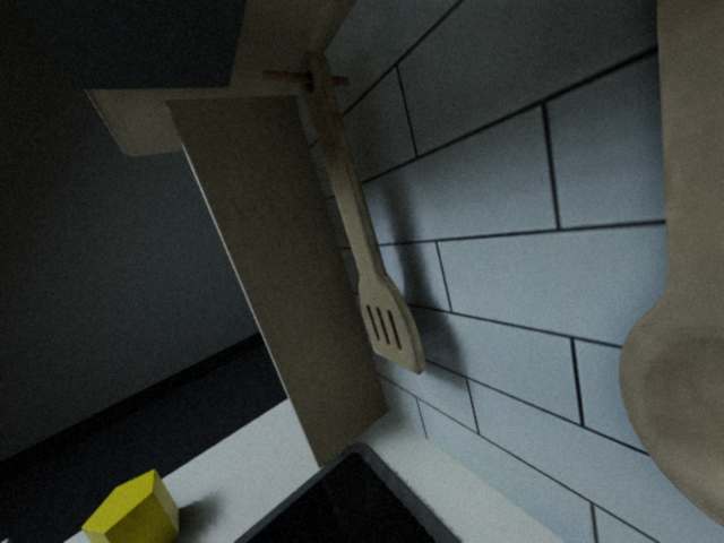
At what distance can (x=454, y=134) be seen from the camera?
0.099 metres

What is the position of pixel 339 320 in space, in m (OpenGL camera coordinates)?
(-0.017, -0.038, -0.207)

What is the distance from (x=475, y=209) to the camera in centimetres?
10.3

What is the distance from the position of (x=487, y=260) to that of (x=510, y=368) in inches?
1.94

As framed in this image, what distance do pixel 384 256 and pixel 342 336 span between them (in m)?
0.081

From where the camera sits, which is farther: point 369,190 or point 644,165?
point 369,190

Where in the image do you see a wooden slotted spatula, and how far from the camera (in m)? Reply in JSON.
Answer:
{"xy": [384, 307], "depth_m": 0.138}

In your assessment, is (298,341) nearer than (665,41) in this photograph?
No

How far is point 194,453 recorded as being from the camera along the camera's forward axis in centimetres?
109.4

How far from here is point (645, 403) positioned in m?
0.063

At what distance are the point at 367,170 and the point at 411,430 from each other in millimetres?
195

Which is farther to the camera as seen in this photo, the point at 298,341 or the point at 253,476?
the point at 253,476

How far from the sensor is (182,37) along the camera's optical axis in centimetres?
10.6

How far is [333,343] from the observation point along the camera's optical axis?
204 millimetres

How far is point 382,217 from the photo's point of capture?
0.150 m

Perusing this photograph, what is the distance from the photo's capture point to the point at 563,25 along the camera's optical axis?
6.6cm

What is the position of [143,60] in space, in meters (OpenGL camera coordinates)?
(-0.092, 0.088, -0.111)

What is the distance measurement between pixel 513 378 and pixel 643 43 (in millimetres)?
113
